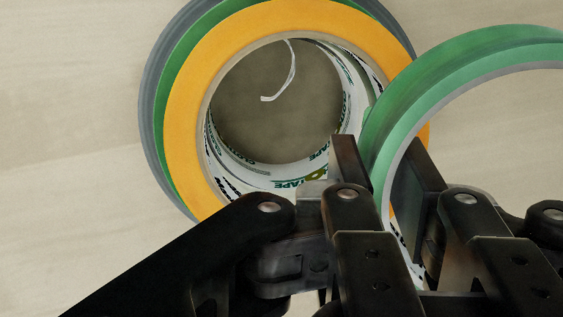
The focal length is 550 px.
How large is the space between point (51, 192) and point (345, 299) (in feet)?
0.882

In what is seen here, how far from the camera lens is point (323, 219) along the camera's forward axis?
0.396 ft

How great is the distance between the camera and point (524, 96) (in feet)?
1.066

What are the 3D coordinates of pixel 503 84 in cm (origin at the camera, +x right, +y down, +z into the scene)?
(13.0, -4.3, 32.2)

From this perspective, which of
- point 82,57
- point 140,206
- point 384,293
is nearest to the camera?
point 384,293

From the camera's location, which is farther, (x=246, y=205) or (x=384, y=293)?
(x=246, y=205)

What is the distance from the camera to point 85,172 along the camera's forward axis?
1.032 ft

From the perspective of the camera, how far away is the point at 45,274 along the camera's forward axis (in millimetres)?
330

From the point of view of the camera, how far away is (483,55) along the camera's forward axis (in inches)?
5.56

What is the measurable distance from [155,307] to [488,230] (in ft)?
0.226

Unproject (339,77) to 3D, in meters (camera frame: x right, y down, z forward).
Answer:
(0.033, -0.046, 0.312)

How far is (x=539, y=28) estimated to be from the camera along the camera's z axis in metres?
0.155

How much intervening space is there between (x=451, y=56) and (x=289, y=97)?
0.168m

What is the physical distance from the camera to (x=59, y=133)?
12.09 inches

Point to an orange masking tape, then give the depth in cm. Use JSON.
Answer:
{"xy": [182, 109], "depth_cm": 21.0}

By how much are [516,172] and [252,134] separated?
0.164 metres

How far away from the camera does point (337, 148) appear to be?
0.509ft

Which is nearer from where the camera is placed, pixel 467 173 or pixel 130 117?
pixel 130 117
